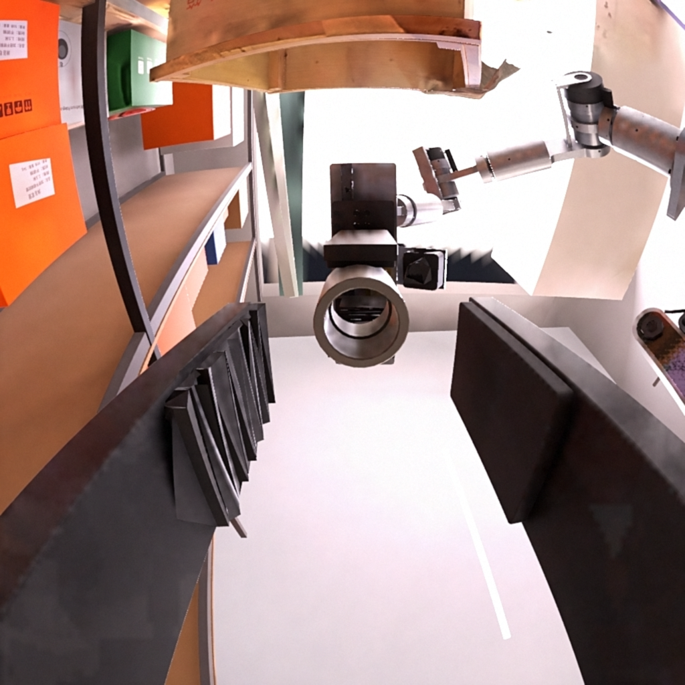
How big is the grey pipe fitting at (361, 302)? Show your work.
Actual size ≈ 3.8 cm
Endpoints: (361, 264), (361, 367)
Size in pixels = 367 - 264 = 103 px
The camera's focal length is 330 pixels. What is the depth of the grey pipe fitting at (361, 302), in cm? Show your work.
Distance from the camera = focal length × actual size / size in pixels = 330 × 3.8 / 103 = 12.2 cm
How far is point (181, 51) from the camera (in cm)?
28.3
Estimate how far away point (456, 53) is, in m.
0.372
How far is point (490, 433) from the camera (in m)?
0.059
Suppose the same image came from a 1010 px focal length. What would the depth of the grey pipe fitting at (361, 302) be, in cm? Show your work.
Distance from the camera = focal length × actual size / size in pixels = 1010 × 3.8 / 103 = 37.3 cm
